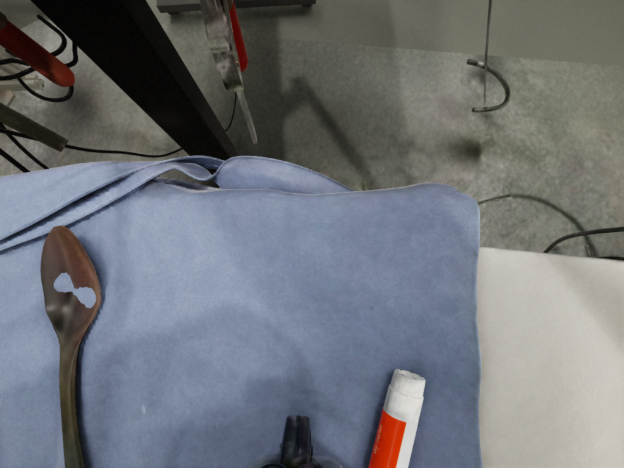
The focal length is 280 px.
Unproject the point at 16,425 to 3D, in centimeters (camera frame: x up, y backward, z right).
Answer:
(-10.8, -15.7, -16.6)

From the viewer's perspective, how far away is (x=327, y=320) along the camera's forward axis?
16.8cm

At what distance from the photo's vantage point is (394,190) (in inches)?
7.10

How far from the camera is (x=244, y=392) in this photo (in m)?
0.160

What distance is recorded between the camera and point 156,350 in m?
0.162

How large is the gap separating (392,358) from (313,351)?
46 millimetres

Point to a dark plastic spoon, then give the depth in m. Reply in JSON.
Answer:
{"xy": [67, 320], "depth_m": 0.165}

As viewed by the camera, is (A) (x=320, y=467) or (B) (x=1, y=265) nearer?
(A) (x=320, y=467)

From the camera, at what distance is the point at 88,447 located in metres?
0.154

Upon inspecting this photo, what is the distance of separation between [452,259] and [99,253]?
8.56 inches

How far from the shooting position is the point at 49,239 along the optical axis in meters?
0.163

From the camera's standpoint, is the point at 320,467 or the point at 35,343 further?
the point at 35,343

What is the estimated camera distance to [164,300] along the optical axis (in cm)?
16.9

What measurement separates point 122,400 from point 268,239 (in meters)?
0.124

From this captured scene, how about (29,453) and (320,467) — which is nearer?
(320,467)

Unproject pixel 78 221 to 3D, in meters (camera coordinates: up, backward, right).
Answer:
(0.008, -0.177, -0.148)

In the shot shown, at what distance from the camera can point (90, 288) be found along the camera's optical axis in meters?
0.170

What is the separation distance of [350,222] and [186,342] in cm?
12.2

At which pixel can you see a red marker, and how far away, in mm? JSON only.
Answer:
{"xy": [391, 440], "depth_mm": 141}
